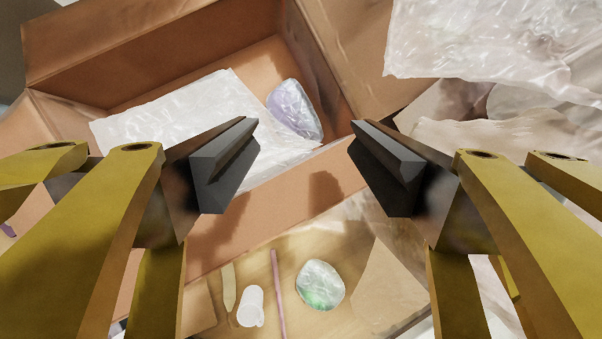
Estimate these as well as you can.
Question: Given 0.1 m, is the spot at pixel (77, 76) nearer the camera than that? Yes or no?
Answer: no

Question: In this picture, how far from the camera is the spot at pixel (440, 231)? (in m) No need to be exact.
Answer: 0.05 m

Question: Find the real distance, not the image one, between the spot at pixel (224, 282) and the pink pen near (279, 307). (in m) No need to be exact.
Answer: 0.09 m

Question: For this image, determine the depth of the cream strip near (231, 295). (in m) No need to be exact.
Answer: 0.32 m

